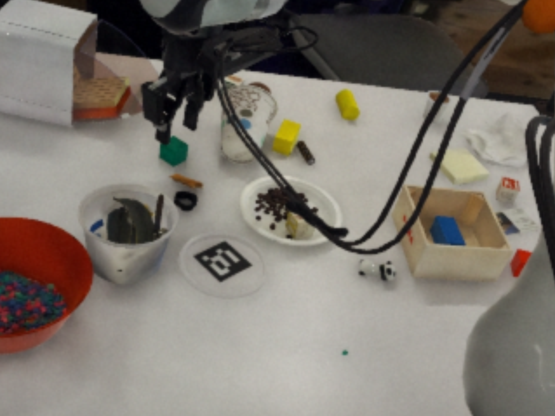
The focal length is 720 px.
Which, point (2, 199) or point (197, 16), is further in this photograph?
point (2, 199)

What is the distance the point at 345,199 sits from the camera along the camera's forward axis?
1.10 m

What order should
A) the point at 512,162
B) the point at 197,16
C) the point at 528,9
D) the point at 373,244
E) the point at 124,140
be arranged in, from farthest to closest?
the point at 512,162 > the point at 124,140 > the point at 373,244 > the point at 197,16 > the point at 528,9

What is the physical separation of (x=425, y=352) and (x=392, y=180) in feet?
1.17

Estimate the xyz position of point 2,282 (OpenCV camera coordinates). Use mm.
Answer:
(-312, 85, 835)

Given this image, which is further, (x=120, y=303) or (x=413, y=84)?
(x=413, y=84)

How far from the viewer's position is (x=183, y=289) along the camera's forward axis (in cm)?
89.2

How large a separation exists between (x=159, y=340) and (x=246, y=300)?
0.12 meters

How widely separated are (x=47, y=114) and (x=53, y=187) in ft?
0.49

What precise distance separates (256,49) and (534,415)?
0.64 meters

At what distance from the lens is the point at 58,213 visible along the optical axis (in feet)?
3.13

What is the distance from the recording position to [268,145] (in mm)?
1169

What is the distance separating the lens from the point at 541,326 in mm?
403

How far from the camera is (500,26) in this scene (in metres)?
0.45

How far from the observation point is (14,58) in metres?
1.03

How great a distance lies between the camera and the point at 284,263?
0.96 meters

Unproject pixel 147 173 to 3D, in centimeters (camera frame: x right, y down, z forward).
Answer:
(-18.8, -5.0, 105.3)
